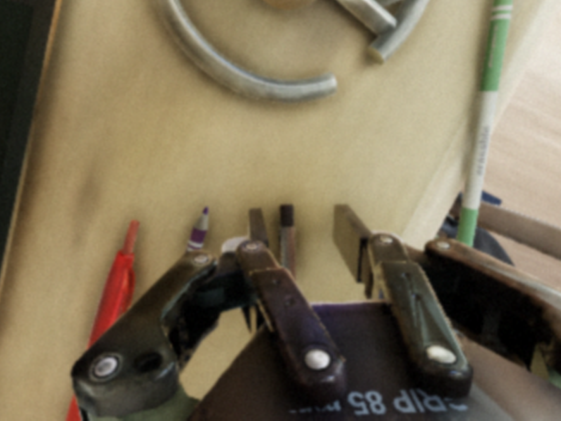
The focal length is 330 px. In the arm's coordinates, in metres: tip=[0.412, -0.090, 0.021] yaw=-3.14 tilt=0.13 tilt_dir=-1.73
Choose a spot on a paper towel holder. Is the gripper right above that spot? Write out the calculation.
Paper towel holder: at (320, 91)
Where the gripper would land: (294, 215)
Gap right in the image ≈ 0.012 m
Gap up in the image ≈ 0.065 m
Image right, in the arm's axes = (cos(yaw), sin(yaw)) = (cos(-3.14), sin(-3.14)) = (-1.000, -0.002)
Image up, in the arm's axes = (-sin(yaw), cos(yaw)) = (0.002, -1.000)
Move = gap right · image right + gap up · image up = 0.012 · (-1.000, -0.002) + 0.065 · (0.002, -1.000) = (-0.012, -0.065) m
New position = tip + move = (0.412, -0.090) + (-0.012, -0.065) = (0.400, -0.155) m
Length of the move = √((-0.012)² + (-0.065)²) = 0.066 m
Lined up (within 0.02 m)? 0.066 ≥ 0.02, so no
